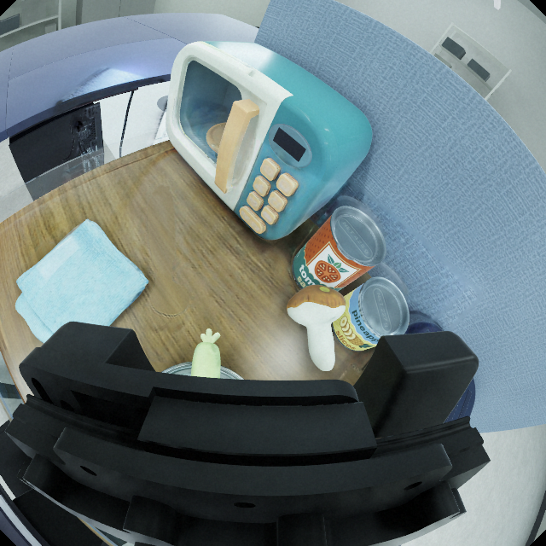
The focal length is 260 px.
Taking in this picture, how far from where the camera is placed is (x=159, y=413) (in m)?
0.028

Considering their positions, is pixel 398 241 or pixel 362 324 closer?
pixel 362 324

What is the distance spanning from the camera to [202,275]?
0.827 ft

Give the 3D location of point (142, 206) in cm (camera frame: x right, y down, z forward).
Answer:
(-14.9, -7.5, 26.1)

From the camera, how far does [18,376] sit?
0.459ft

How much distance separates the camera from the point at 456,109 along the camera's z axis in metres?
0.156

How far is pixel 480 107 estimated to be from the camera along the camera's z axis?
13.8 cm

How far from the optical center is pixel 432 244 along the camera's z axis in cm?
24.8

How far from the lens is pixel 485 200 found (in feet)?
0.594

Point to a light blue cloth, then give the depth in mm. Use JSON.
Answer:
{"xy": [78, 261], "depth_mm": 203}

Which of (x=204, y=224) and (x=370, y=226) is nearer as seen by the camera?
(x=370, y=226)

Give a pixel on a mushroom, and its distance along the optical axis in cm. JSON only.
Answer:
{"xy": [322, 312], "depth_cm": 23.1}

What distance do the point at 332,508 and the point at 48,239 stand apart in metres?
0.317

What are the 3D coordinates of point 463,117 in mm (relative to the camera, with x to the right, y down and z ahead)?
(170, -139, 156)

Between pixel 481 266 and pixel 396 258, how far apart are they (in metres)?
0.108

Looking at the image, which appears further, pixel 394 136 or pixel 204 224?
pixel 204 224

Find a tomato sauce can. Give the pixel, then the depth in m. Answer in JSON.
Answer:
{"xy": [358, 242], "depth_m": 0.234}

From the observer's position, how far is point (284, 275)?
284 mm

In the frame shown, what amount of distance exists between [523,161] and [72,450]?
29.2 cm

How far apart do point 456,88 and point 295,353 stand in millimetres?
298
